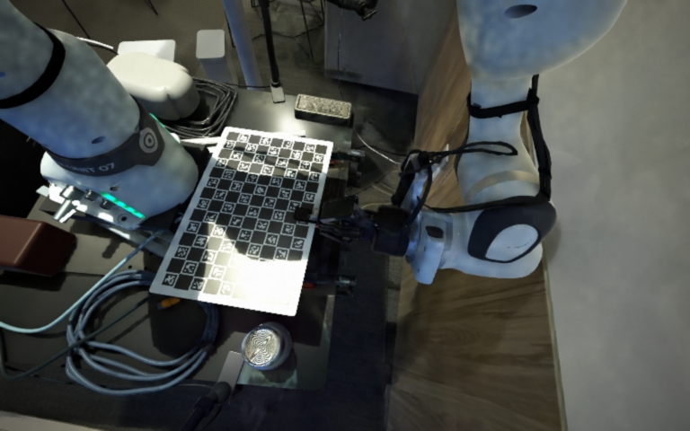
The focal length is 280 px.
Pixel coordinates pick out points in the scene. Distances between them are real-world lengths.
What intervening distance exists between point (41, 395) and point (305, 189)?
141.3cm

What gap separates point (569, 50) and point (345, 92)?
1.700 m

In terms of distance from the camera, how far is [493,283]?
1.809 feet

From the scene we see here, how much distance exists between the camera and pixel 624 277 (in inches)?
12.03

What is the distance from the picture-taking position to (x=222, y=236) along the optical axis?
0.407 metres

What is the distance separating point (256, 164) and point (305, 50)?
1.748 metres

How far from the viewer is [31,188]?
49.5cm

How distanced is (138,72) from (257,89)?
795mm

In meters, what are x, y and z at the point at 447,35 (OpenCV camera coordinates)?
(0.491, -0.860, 1.315)

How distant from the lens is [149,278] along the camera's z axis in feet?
1.484

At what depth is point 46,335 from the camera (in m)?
0.424

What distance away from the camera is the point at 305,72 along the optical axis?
1.791 metres

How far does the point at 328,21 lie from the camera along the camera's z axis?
1.473 metres

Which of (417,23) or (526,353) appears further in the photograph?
(417,23)

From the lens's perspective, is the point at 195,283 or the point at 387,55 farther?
the point at 387,55

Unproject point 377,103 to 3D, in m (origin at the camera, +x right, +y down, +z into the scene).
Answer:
(0.206, -0.703, 1.731)

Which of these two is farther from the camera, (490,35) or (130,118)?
(130,118)

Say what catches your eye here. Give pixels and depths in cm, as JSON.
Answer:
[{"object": "black cable coil", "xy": [218, 103], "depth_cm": 62.6}, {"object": "rectangular block", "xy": [322, 111], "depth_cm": 61.9}, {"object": "reddish-brown box", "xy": [41, 240], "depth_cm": 41.8}, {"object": "checkerboard calibration board", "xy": [228, 246], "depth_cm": 40.1}, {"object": "round metal can", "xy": [263, 345], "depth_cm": 38.2}]
